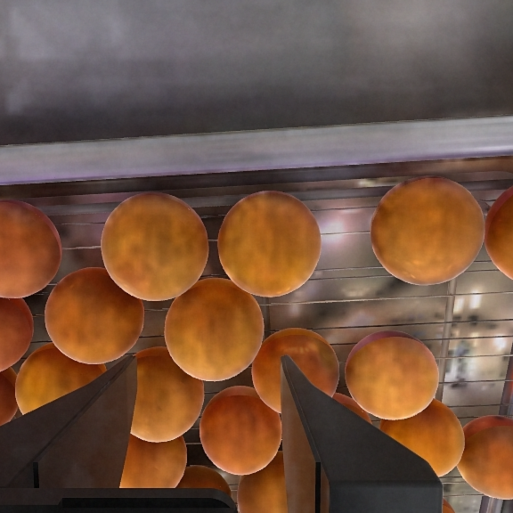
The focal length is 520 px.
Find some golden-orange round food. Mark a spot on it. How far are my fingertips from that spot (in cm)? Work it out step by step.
Where the fingertips would meet: at (208, 373), depth ≈ 17.0 cm
Golden-orange round food: at (231, 334), depth ≈ 18.8 cm
Forward = object depth - fingertip depth = 18.8 - 17.0 = 1.8 cm
Right of the fingertips ≈ 0.6 cm
Down from the fingertips ≈ -1.0 cm
Total distance = sqrt(forward^2 + right^2 + down^2) = sqrt(1.8^2 + 0.6^2 + (-1.0)^2) = 2.1 cm
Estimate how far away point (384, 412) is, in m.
0.21
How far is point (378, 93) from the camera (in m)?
0.20
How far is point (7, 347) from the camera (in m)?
0.20
